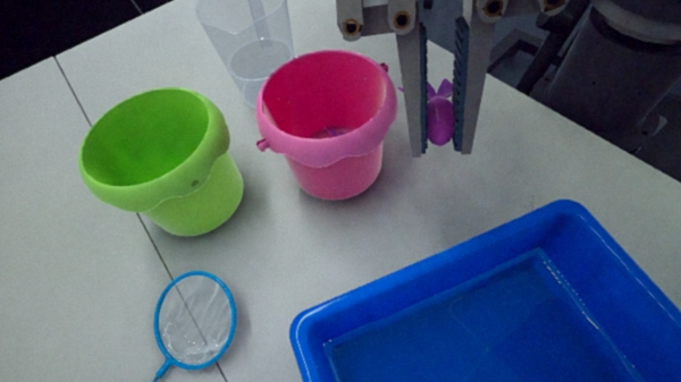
Q1. Tell me how far into the scene the pink bucket @ (x=354, y=82) sits, measured from the camera. A rough figure will do.
A1. Around 13 in

Q2. Give me the direct distance from the blue fish net @ (x=202, y=322) to the pink bucket @ (x=354, y=82). A rough figure will do.
A2. Around 10 in

Q3. Is the green bucket @ (x=125, y=151) more distant from the camera than 20 in?
A3. Nope

Q4. Let me know the depth of the blue fish net @ (x=202, y=322). A rough figure will do.
A4. Around 11 in

Q5. depth of point (x=541, y=66)
A rough figure will do.
A5. Around 26 in

Q6. In terms of depth, which comes first from the camera: point (x=236, y=125) or point (x=553, y=24)?
A6. Point (x=236, y=125)

Q7. I'd like the distance from the camera to point (x=638, y=221). A rough figure will do.
A7. Around 12 in

Q8. what depth is point (x=654, y=44) at
A rough figure will do.
A8. Around 12 in

